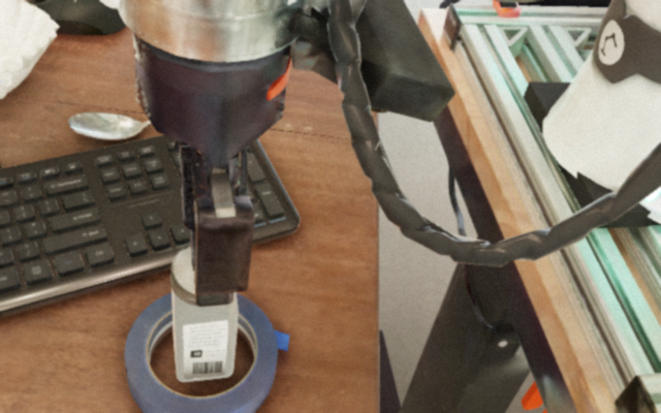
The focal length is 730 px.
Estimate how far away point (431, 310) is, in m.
1.557
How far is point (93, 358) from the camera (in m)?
0.535
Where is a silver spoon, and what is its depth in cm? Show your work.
Position in the image: (128, 129)
Opposite edges: (68, 121), (141, 131)
Size in the image = √((141 - 68)² + (131 - 121)²) = 74 px
True size ≈ 6.7 cm
Distance from the camera = focal length × true size / size in the image = 730 × 6.7 / 74 = 66.1 cm
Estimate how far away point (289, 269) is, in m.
0.615
